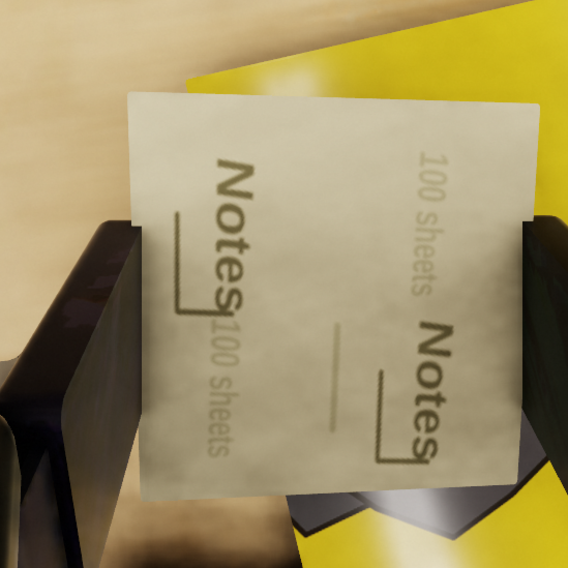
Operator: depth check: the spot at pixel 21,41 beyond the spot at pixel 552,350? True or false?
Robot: True.
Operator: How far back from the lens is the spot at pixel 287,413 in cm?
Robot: 8.2
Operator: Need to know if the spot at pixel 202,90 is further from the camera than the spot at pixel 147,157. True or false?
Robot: True.
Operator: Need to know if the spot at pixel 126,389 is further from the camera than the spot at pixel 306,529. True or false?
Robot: False.
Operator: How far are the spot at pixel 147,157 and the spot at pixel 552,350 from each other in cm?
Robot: 5.3
